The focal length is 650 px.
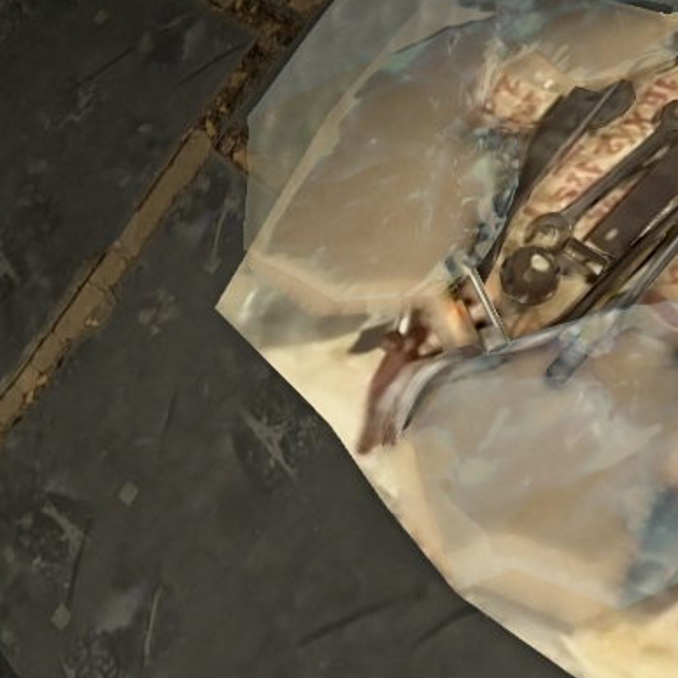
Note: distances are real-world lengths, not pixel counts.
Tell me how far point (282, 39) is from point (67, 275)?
0.312 m

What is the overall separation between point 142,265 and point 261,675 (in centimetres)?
36.0

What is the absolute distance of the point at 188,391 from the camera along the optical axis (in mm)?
585

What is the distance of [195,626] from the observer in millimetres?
542

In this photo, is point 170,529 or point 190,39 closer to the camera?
point 170,529

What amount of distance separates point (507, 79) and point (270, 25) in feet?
0.839

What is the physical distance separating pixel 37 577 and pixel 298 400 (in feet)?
0.907

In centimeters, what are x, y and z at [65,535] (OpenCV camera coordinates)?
(-23.0, 16.4, 60.5)

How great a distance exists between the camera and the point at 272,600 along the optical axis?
0.521 metres

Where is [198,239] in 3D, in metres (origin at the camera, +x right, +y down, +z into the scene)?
(-0.127, -0.094, 0.612)

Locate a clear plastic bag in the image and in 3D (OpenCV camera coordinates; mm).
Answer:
(522, 470), at (118, 83, 415)

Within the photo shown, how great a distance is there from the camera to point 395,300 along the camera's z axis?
51.7 centimetres

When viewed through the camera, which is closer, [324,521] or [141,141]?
[324,521]

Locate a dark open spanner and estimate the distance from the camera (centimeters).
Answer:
(579, 205), 46.7 centimeters

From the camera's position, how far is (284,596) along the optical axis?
20.38 inches

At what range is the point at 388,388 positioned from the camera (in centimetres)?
50.6

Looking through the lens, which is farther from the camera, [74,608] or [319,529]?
[74,608]

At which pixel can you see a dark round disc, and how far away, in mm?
(538, 286), 465 mm

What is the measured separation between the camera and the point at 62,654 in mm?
584

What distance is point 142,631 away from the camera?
559 millimetres
